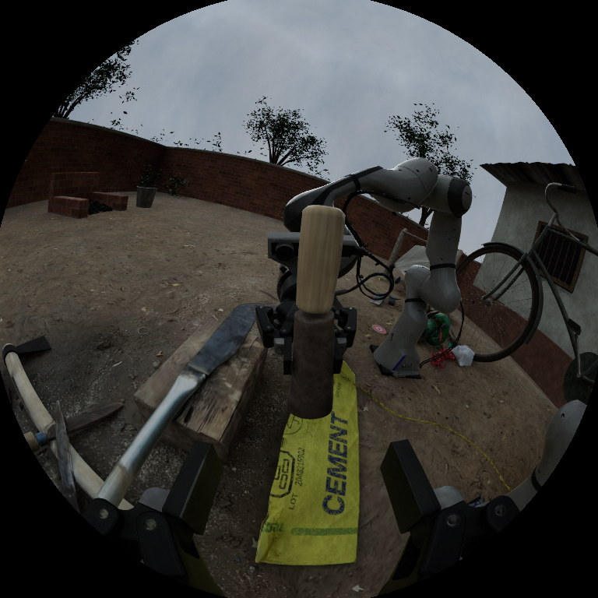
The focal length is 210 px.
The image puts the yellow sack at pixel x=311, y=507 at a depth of 22.9 cm.
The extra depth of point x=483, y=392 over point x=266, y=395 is 18.9 cm.
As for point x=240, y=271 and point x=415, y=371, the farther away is point x=240, y=271.
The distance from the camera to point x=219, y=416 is 27.1 cm.
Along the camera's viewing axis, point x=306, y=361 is 19.4 cm out.
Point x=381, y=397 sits 58.5 cm from the camera.
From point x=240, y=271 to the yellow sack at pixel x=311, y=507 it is 110.2 cm.
